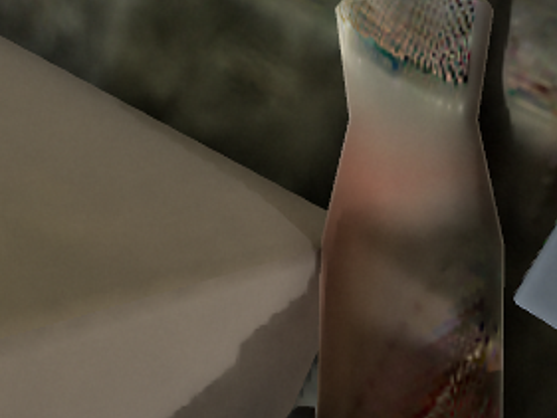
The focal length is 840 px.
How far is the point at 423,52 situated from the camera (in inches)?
4.16

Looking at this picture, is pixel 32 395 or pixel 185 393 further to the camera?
pixel 185 393

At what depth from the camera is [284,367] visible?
12.5 centimetres

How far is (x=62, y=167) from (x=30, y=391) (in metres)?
0.04

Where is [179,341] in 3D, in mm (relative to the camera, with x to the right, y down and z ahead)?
(-10, 14, 90)

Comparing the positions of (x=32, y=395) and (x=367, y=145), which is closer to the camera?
(x=32, y=395)

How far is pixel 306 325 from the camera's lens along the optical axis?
0.410ft

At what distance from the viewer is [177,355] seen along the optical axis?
0.09 meters

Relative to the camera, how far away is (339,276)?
0.362 ft

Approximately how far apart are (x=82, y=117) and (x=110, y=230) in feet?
0.14

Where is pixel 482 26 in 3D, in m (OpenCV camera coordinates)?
(0.027, -0.024, 0.109)

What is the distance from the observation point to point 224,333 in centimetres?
9.9

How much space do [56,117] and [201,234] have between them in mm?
36

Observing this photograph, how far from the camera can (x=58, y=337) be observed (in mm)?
70

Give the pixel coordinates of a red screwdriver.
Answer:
[399,274]

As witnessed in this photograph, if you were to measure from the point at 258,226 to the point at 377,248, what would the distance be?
0.02 m

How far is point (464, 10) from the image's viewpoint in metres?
0.11
